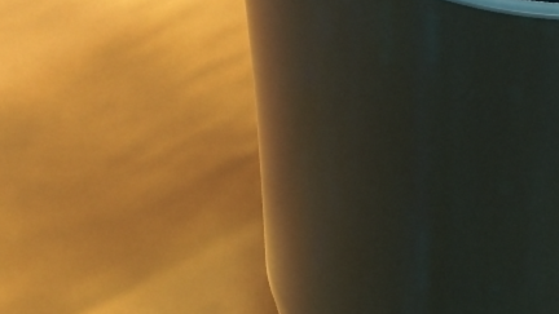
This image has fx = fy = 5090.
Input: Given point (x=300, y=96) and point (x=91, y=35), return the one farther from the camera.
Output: point (x=91, y=35)
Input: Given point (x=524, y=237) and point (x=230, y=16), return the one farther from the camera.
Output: point (x=230, y=16)
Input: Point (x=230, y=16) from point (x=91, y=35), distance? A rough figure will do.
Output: 2 centimetres
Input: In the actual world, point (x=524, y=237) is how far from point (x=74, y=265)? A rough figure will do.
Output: 8 centimetres
